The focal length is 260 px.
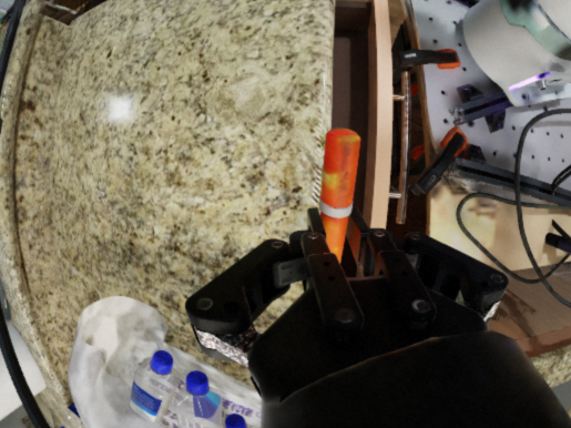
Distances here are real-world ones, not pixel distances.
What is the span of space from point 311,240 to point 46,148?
49.4 centimetres

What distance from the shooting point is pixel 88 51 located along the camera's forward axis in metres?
0.279

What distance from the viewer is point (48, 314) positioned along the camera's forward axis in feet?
1.054

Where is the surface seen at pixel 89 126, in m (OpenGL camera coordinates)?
(-0.295, 0.123, -0.294)

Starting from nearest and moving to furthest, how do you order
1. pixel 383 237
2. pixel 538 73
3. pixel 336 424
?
pixel 336 424 → pixel 383 237 → pixel 538 73

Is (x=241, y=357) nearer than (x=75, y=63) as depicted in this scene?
Yes

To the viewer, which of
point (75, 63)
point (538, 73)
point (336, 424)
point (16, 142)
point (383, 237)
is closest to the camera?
point (336, 424)

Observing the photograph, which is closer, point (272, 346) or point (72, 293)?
point (272, 346)

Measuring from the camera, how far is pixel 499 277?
3.19 inches

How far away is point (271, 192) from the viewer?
0.255 metres

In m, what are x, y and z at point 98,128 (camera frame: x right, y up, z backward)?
(-0.271, 0.117, -0.290)

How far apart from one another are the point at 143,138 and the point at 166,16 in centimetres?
16.9

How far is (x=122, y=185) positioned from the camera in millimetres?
292

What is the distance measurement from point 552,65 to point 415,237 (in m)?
0.281

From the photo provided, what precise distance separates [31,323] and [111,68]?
0.447 metres

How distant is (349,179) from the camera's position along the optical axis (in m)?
0.134

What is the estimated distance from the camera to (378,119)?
0.259 metres

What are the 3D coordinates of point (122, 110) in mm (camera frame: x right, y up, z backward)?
(-218, 132, -277)

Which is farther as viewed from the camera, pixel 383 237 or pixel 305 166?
pixel 305 166

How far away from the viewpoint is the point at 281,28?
0.224m

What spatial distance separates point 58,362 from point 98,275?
261mm

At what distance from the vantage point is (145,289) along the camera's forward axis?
311mm

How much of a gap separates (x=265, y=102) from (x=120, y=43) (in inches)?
10.24
